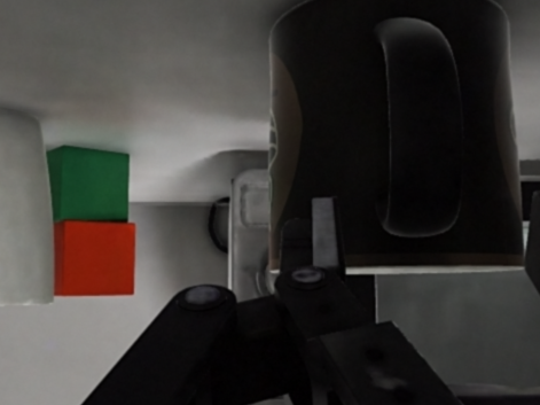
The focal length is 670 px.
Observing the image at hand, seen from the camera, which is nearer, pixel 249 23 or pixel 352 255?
pixel 352 255

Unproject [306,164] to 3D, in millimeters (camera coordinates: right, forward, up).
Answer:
(12, 214, 12)

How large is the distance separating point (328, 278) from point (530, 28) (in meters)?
0.176

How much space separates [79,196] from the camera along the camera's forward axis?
0.454 metres

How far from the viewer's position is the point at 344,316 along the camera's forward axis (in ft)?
0.356

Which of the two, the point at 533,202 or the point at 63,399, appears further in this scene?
the point at 63,399

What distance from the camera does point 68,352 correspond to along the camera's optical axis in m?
0.732

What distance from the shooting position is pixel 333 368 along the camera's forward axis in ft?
0.301

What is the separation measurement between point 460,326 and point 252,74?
48.2cm

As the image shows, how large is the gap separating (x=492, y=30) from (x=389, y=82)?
0.072m

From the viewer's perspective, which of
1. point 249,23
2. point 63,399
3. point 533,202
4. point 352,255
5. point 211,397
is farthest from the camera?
point 63,399

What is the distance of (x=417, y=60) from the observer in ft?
0.547

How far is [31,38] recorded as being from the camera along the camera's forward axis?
0.855 ft

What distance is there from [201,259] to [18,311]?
0.201 meters

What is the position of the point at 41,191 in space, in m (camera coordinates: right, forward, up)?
(-0.122, 0.365, 0.006)

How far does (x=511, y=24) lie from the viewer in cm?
24.6

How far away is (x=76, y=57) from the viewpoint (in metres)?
0.283
